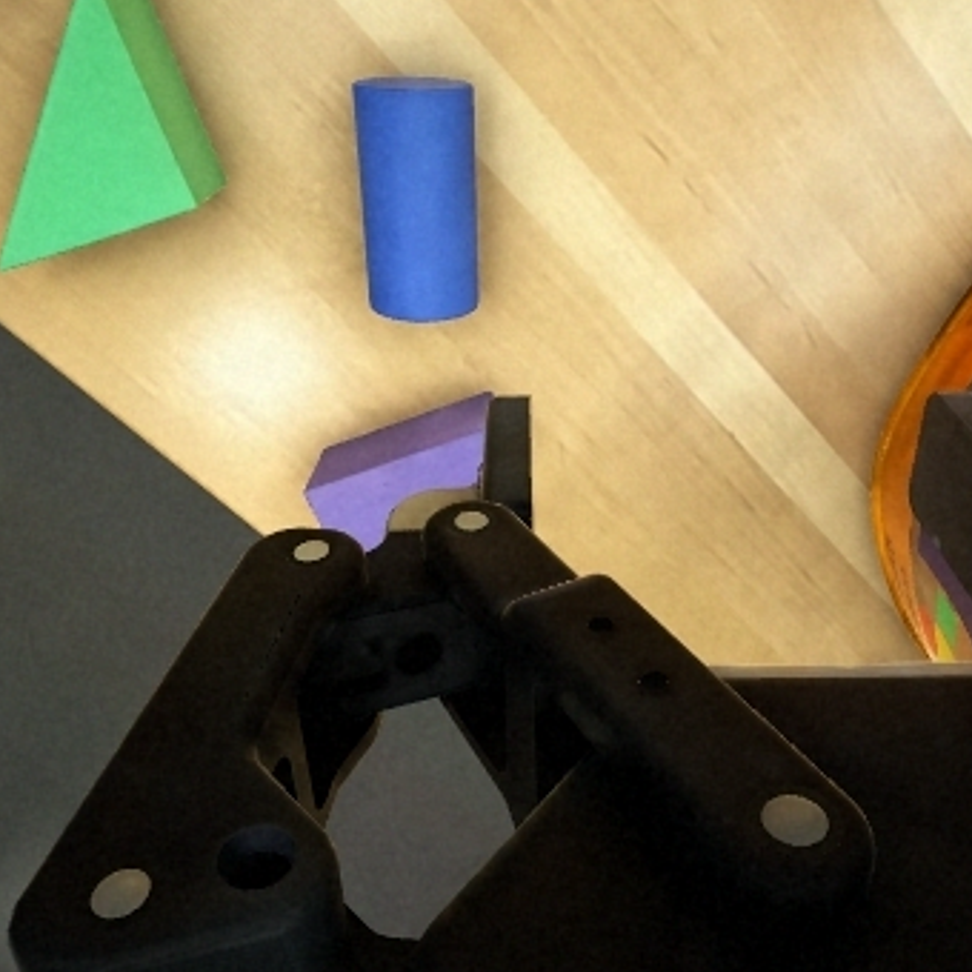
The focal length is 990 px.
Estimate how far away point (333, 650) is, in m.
0.113
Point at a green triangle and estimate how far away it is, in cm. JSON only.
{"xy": [98, 104], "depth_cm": 30.8}
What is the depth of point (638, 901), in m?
0.075
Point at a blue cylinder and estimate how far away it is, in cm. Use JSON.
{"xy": [421, 255], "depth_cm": 32.9}
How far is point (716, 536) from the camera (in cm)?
42.9
